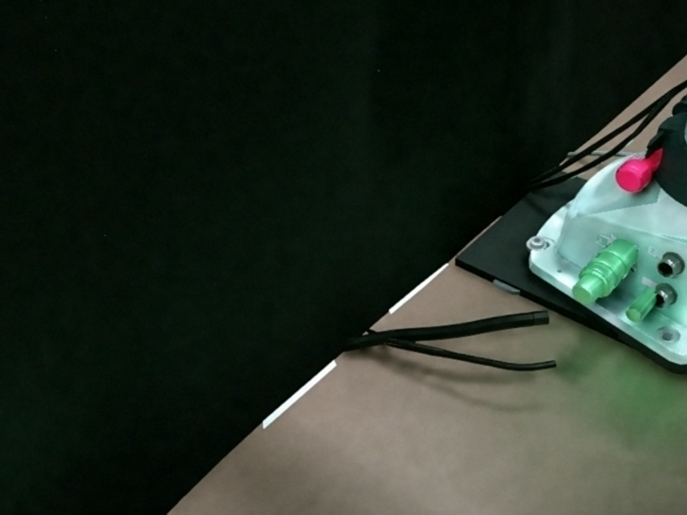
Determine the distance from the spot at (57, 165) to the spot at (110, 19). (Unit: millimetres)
The estimated distance from the spot at (110, 19) to the spot at (57, 165) is 74 millimetres.

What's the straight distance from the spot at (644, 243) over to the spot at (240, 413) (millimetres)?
Straight-line distance, the spot at (644, 243) to the spot at (240, 413): 321 millimetres.

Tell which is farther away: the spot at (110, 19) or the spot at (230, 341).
Comparing the spot at (110, 19) with the spot at (230, 341), the object at greater depth is the spot at (230, 341).

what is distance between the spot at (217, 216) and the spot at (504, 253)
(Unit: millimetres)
The estimated distance from the spot at (504, 253) to the spot at (217, 216) is 325 millimetres.

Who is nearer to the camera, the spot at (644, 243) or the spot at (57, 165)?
Weighing the spot at (644, 243) against the spot at (57, 165) for camera distance, the nearer is the spot at (57, 165).

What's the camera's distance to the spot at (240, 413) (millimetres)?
In camera coordinates, the spot at (240, 413) has a depth of 605 millimetres.

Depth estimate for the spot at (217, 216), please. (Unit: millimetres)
Along the camera's viewing axis, the spot at (217, 216) is 505 millimetres out.

